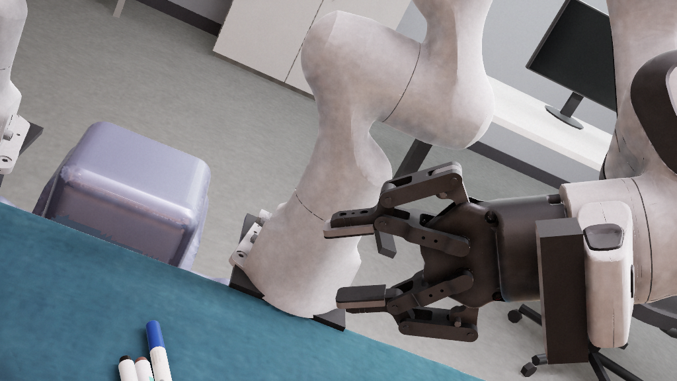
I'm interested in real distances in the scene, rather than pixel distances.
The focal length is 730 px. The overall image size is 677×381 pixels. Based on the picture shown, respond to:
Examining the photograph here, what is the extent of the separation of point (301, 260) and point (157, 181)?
0.26m

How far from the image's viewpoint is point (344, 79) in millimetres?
856

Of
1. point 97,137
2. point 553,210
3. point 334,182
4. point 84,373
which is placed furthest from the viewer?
point 97,137

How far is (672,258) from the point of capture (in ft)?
1.53

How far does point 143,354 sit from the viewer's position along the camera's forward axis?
0.79m

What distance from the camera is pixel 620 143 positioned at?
1.796 feet

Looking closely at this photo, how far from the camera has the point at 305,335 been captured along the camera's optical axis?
95.6 cm

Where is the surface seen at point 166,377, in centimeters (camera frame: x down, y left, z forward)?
(19.4, 17.8, 75.2)

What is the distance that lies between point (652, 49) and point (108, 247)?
0.67 metres

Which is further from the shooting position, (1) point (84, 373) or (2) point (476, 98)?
(2) point (476, 98)

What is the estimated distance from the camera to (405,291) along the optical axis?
556 mm

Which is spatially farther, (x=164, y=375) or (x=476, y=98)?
(x=476, y=98)

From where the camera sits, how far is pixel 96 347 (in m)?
0.77

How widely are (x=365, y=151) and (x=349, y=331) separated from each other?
0.27m

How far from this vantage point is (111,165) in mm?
1040

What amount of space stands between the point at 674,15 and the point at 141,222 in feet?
2.36

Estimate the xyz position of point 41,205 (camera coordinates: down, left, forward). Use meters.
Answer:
(0.022, 0.443, 1.080)
